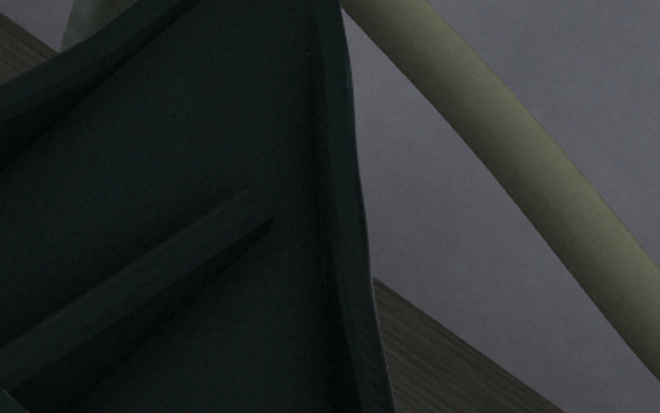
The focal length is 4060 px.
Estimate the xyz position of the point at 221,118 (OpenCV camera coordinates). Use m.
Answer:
(-0.011, -0.009, 0.411)

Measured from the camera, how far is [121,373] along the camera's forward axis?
39.0 cm

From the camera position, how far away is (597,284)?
0.453 m

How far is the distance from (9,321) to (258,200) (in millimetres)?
29

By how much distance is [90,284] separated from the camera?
0.395 metres

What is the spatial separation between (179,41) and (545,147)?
0.056 meters

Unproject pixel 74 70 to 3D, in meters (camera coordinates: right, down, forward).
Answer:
(-0.025, -0.014, 0.404)

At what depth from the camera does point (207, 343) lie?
39.5 cm

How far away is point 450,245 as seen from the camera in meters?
0.931

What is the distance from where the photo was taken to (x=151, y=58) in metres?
0.414

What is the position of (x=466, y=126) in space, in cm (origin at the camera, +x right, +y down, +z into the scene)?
(1.6, -0.9, 46.2)

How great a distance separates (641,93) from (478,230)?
70 millimetres

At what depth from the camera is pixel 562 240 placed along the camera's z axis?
455mm

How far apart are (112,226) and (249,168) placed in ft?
0.056

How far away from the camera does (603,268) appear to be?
451mm

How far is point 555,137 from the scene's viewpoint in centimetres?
89.0
